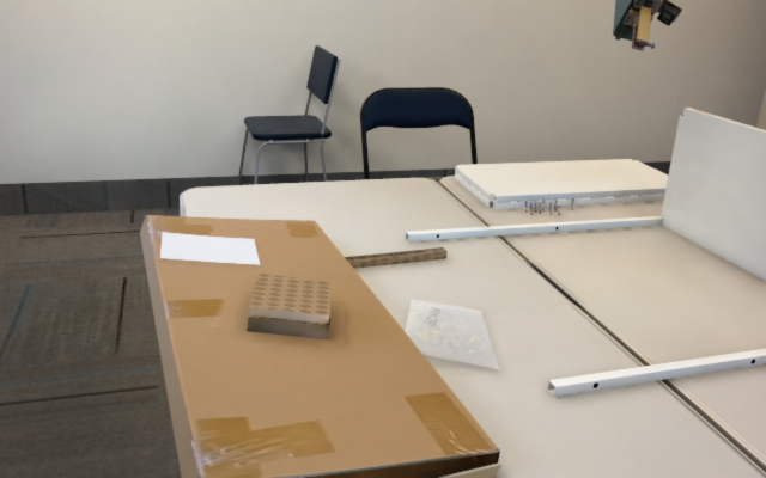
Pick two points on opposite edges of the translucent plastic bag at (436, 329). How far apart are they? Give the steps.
Physical size ≈ 12.0 cm
Edge pixels: (406, 324), (490, 340)
Size in pixels = √((490 - 406)² + (340 - 324)²) = 86 px
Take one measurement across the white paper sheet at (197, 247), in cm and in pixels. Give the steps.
Physical size ≈ 14.5 cm
Edge pixels: (161, 245), (257, 252)
Size in pixels = √((257 - 161)² + (252 - 245)²) = 96 px
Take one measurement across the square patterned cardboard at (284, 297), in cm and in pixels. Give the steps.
Physical size ≈ 9.9 cm
Edge pixels: (252, 294), (330, 303)
Size in pixels = √((330 - 252)² + (303 - 294)²) = 79 px
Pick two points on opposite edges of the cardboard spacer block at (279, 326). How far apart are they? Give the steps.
Physical size ≈ 10.0 cm
Edge pixels: (247, 326), (328, 328)
Size in pixels = √((328 - 247)² + (328 - 326)²) = 81 px
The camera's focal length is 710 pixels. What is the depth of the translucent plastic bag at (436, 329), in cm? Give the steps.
Distance = focal length · physical size / size in pixels = 710 · 12.0 / 86 = 99.1 cm
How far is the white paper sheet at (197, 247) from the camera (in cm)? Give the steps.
Distance = focal length · physical size / size in pixels = 710 · 14.5 / 96 = 107.2 cm
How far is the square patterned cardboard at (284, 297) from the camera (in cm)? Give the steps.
Distance = focal length · physical size / size in pixels = 710 · 9.9 / 79 = 89.0 cm
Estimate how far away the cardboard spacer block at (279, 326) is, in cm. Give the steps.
Distance = focal length · physical size / size in pixels = 710 · 10.0 / 81 = 87.7 cm
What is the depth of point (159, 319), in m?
0.91
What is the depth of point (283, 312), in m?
0.87
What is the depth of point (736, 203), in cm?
128.4
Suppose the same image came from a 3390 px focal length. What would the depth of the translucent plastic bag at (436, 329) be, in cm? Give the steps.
Distance = focal length · physical size / size in pixels = 3390 · 12.0 / 86 = 473.0 cm
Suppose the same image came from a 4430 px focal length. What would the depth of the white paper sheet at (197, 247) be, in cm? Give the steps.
Distance = focal length · physical size / size in pixels = 4430 · 14.5 / 96 = 669.1 cm
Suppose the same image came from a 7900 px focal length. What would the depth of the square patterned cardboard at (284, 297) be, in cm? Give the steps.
Distance = focal length · physical size / size in pixels = 7900 · 9.9 / 79 = 990.0 cm
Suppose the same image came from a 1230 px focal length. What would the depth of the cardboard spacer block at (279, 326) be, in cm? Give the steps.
Distance = focal length · physical size / size in pixels = 1230 · 10.0 / 81 = 151.9 cm
